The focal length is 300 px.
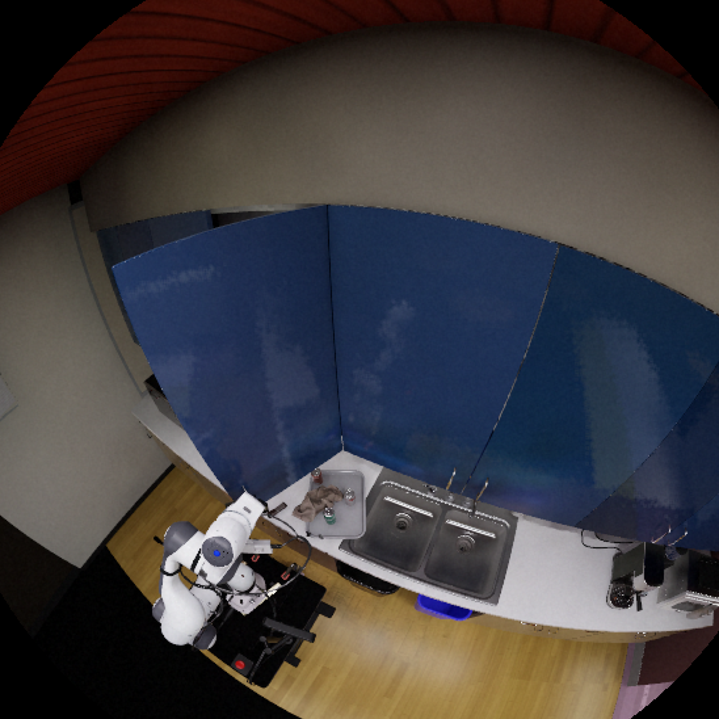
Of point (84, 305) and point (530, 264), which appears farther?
point (84, 305)

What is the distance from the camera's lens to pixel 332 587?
1.72 meters

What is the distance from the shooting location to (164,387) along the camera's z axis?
1.649 feet

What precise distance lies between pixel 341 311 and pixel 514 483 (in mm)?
703

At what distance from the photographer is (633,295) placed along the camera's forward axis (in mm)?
365

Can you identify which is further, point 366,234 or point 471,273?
point 366,234

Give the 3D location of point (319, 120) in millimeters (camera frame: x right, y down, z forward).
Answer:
(-88, -494, 476)

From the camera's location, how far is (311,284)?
0.65 meters

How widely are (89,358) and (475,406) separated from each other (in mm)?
2401

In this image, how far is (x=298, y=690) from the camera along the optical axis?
1.05 metres

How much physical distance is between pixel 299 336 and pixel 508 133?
60.6 centimetres

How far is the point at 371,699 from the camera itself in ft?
3.31

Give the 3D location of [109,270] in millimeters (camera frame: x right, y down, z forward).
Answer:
(-1556, -562, 1349)

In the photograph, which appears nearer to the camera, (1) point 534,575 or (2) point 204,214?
(2) point 204,214

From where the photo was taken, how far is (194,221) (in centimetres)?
77.3

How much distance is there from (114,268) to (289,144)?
1.452 feet

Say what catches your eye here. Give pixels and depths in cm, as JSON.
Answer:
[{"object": "cupboard door", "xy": [222, 373], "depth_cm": 58.8}, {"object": "brown crumpled cloth", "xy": [318, 495], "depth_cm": 145.2}, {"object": "espresso machine", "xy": [642, 574], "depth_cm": 66.4}]

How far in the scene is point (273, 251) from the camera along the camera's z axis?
0.54m
